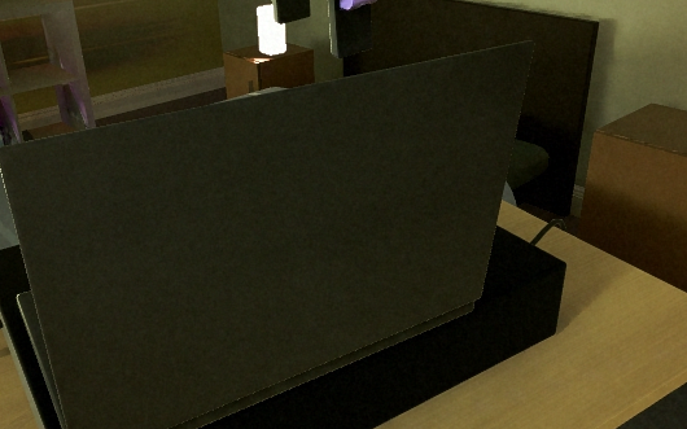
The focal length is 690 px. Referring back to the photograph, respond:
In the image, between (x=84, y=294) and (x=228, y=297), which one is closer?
(x=84, y=294)

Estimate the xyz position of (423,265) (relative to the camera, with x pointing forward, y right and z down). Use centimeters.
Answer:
(52.4, 6.0, 3.8)

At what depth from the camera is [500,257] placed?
0.686 metres

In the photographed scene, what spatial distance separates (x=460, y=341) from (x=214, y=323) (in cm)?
27.1

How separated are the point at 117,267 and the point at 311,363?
7.39 inches

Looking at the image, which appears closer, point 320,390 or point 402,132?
point 402,132

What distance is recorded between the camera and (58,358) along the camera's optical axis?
384 mm

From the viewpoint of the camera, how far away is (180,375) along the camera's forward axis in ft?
1.452

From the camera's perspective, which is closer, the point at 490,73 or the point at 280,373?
the point at 490,73

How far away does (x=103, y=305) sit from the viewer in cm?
38.2

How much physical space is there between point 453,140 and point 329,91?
116mm

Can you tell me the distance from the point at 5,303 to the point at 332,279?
0.338 m

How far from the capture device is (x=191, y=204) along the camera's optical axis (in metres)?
0.380

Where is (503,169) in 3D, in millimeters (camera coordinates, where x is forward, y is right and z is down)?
(518, 120, -34)

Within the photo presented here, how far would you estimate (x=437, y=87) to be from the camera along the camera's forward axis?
1.436 feet

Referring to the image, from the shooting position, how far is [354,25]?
34.2cm

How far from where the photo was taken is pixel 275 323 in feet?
1.531
